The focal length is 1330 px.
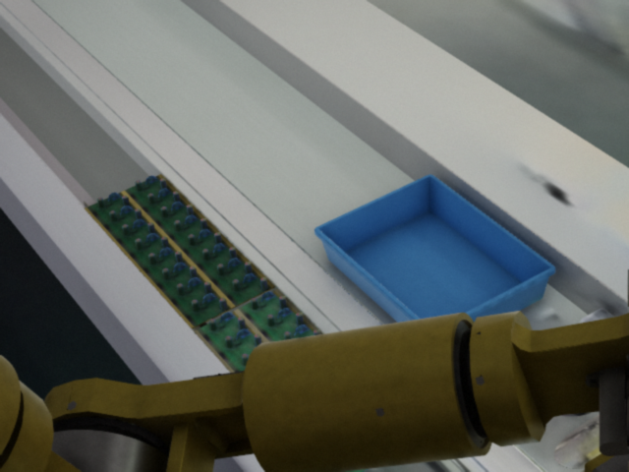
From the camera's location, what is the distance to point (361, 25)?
188.7 cm

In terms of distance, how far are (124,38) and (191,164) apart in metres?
0.310

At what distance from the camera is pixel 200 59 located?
164.1 centimetres

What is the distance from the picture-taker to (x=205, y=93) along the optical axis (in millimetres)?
1577

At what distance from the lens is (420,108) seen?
1.704 m

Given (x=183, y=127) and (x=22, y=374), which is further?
(x=22, y=374)

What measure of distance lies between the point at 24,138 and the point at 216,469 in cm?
56.7

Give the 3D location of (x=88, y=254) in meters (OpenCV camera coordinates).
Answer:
(-0.233, 0.019, 1.367)

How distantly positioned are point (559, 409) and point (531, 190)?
38.05 inches

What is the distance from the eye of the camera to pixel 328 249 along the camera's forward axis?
129.1 cm

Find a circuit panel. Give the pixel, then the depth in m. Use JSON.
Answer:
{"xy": [139, 219], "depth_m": 1.397}

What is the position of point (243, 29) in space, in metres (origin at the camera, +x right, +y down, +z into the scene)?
(-0.088, -0.253, 1.629)

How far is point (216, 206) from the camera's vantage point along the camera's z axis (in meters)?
1.402

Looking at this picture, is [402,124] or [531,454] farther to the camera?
[402,124]

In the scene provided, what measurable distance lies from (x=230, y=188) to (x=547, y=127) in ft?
1.469

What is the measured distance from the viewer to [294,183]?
1.419 meters

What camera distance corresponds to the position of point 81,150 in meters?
1.568

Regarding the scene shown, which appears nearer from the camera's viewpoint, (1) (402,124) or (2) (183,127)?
(2) (183,127)
